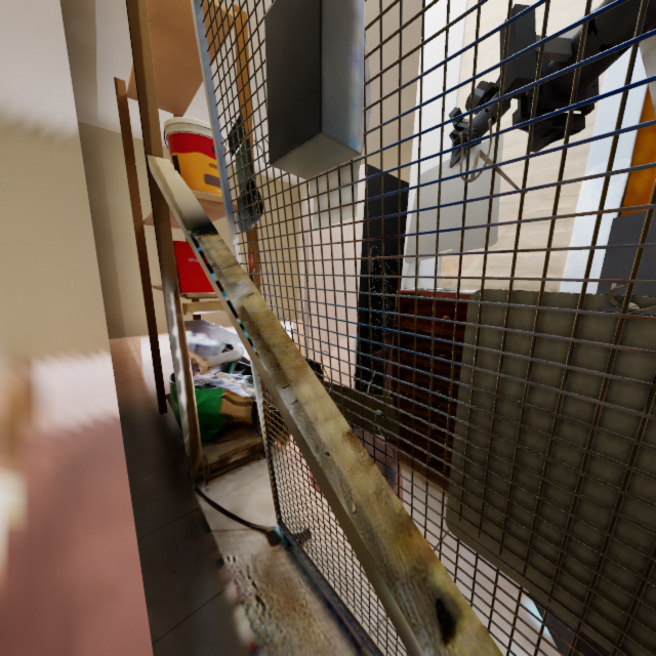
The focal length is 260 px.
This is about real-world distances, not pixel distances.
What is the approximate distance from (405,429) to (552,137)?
43.68 inches

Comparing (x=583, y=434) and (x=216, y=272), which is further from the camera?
(x=216, y=272)

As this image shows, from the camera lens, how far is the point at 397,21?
1746 millimetres

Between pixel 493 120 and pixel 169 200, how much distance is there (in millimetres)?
938

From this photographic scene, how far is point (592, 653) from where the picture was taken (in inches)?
24.06

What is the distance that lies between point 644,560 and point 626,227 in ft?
2.007

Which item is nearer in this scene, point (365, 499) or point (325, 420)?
point (365, 499)

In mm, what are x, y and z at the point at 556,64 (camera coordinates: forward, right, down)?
(323, 284, -329)

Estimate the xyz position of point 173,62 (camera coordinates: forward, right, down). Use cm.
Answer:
(110.5, -65.8, -113.4)

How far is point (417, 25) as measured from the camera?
1.770 m

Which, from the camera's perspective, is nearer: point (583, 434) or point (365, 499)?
point (583, 434)

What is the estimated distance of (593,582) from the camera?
0.246 m

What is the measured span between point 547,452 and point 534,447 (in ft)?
0.064

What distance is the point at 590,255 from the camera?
19.7 cm

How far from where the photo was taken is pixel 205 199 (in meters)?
0.927

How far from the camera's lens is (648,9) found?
0.817 ft

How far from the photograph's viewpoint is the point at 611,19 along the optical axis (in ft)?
0.876
